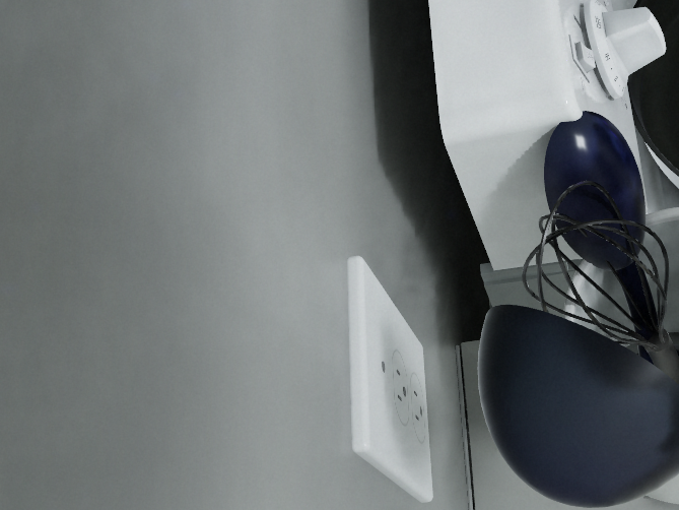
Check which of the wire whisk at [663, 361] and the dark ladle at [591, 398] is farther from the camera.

My answer is the wire whisk.

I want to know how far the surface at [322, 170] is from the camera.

35.6 cm from the camera.

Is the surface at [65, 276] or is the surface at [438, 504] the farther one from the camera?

It would be the surface at [438, 504].

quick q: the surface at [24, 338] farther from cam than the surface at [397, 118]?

no

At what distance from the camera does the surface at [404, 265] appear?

Depth: 49.3 cm.

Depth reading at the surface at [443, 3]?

I'd estimate 41.8 cm.

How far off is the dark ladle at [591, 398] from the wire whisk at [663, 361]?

About 22.3 cm, straight-line.

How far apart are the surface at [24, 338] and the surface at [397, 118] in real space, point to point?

About 41.2 cm.

